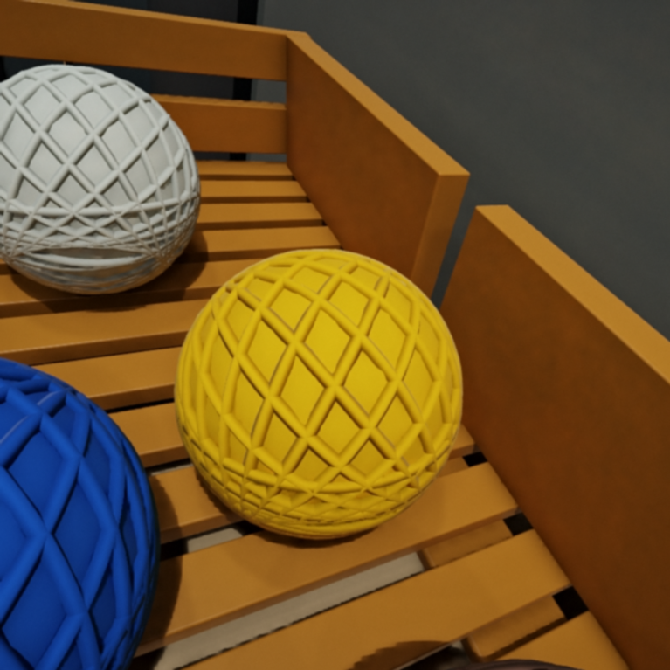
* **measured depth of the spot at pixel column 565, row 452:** 16.7 cm.
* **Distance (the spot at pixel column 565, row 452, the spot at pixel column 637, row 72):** 16.7 cm.
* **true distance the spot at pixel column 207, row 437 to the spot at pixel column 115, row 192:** 10.7 cm.
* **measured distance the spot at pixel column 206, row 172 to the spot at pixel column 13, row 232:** 17.9 cm.
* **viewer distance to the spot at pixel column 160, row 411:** 19.4 cm.
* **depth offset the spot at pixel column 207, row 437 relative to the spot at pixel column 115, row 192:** -5.4 cm.
